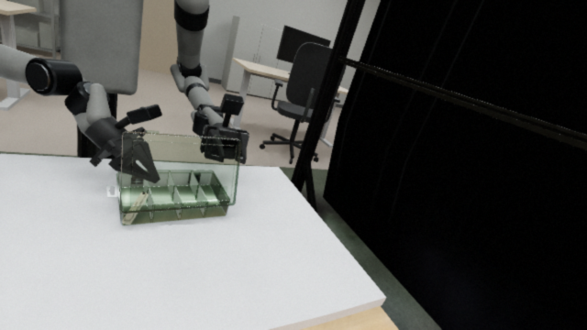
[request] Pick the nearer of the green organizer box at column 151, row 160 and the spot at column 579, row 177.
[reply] The green organizer box at column 151, row 160.
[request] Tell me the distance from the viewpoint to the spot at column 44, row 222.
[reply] Around 17.8 inches.
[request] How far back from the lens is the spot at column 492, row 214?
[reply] Around 44.8 inches.
